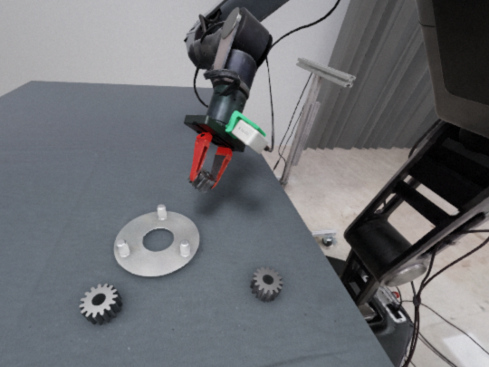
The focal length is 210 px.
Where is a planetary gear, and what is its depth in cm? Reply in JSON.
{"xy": [270, 281], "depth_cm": 30.3}
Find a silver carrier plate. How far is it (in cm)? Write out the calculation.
Location: (129, 244)
Edge pixels: (119, 265), (194, 224)
Size in pixels = sqrt((194 - 119)**2 + (265 - 224)**2) = 85 px
Real size ~ 13.6 cm
Distance from the camera = focal length * real size / size in pixels = 210 * 13.6 / 85 = 33.6 cm
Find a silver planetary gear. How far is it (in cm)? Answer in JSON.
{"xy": [205, 185], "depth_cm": 34.5}
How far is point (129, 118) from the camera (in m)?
0.736
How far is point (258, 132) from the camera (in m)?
0.285
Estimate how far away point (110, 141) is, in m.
0.601
